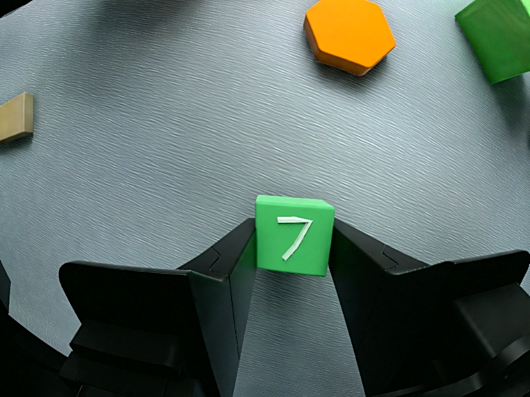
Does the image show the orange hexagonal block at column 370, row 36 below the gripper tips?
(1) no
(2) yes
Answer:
(1)
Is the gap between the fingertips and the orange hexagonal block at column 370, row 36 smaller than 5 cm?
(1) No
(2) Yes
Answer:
(1)
